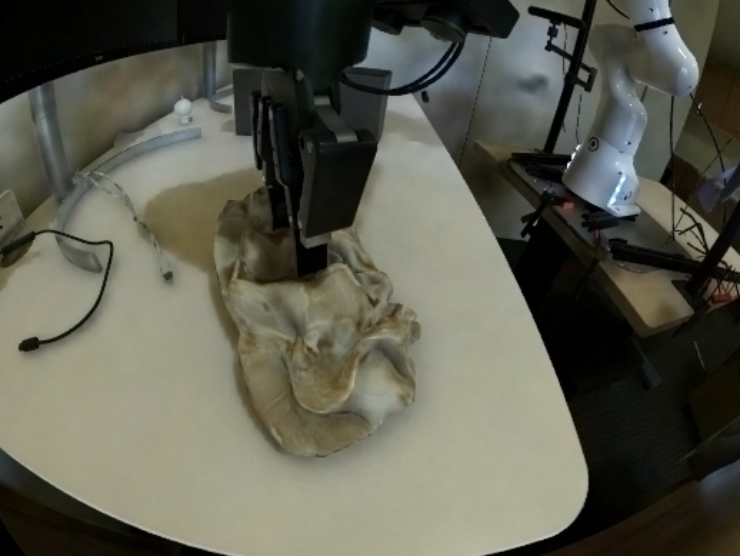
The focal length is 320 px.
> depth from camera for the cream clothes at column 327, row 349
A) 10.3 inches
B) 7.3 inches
B
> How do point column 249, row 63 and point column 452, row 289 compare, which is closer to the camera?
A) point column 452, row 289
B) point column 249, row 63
B
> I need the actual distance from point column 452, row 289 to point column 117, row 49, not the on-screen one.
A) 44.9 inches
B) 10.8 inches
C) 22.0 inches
C
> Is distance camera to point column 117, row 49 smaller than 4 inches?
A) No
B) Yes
A
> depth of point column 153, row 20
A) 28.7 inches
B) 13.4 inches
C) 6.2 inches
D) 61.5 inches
B
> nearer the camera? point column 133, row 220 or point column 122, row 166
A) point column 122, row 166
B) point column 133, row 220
B
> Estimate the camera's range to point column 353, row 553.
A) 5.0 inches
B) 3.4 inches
A
